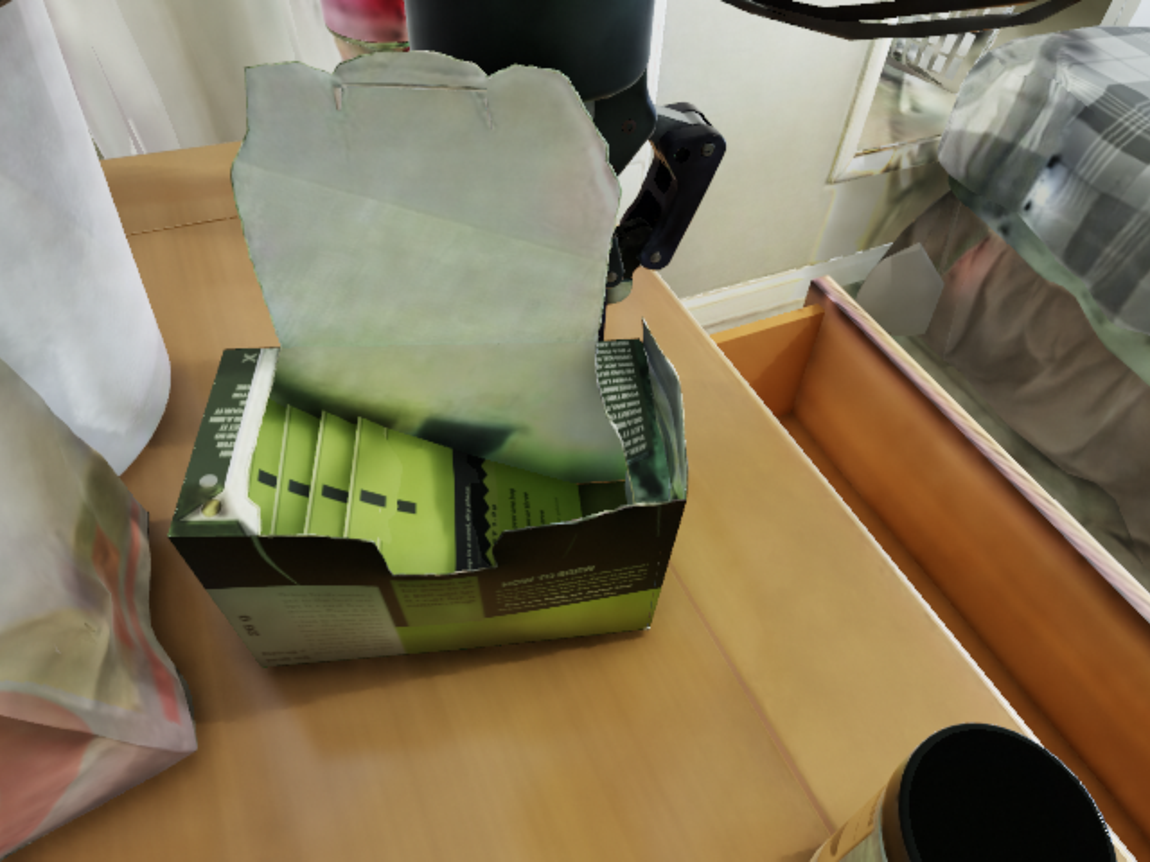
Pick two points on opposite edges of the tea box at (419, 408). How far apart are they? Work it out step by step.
Actual span ≈ 17.5 cm
Endpoints: (387, 50), (441, 651)
Span in the image = √((441 − 387)² + (651 − 50)²) = 603 px
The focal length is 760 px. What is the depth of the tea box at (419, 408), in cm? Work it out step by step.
Distance = focal length × actual span / span in the image = 760 × 17.5 / 603 = 22.1 cm
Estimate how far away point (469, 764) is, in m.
0.240
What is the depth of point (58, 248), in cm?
23.5
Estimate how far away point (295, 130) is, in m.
0.182
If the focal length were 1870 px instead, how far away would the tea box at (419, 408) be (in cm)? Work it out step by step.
Distance = focal length × actual span / span in the image = 1870 × 17.5 / 603 = 54.3 cm
